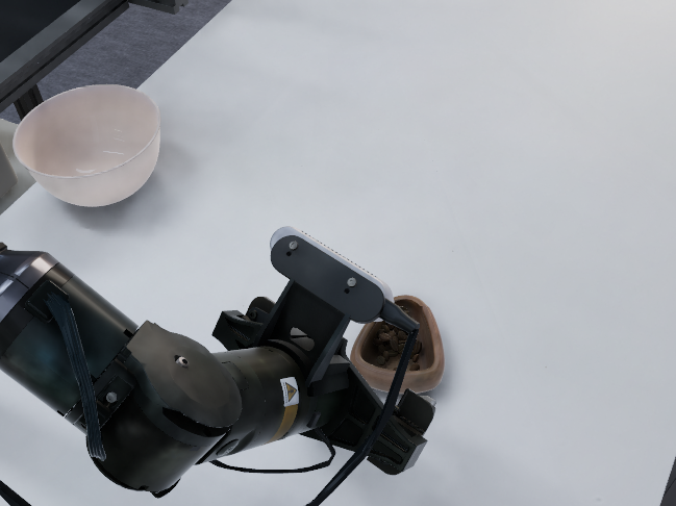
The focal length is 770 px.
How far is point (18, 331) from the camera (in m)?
0.339
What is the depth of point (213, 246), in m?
0.749
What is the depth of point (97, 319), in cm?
35.2
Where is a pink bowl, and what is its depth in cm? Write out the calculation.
Location: (88, 157)
Endpoints: (12, 145), (159, 145)
Size in the image = 159 - 12 = 147 px
Physical size ≈ 14.6 cm
Depth = focal length × physical size / size in the image = 770 × 14.6 / 147 = 76.5 cm
